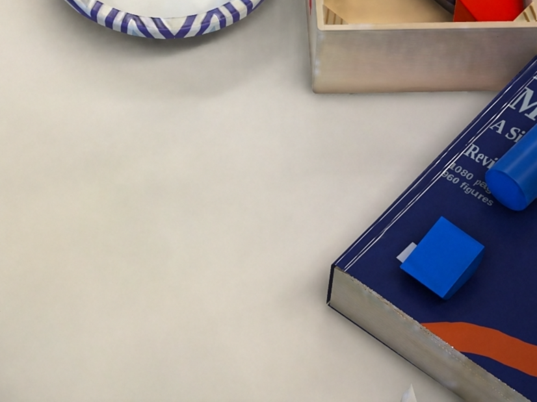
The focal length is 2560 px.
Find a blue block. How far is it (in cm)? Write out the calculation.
Location: (440, 248)
Edges: (425, 285), (464, 232)
Size in the image = √((464 − 425)² + (285 − 232)²) = 66 px
Real size ≈ 3.7 cm
Depth = focal length × real size ÷ size in the image = 2560 × 3.7 ÷ 66 = 143.5 cm
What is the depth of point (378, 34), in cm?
149.3
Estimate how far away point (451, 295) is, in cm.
139.5
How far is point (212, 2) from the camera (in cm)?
158.2
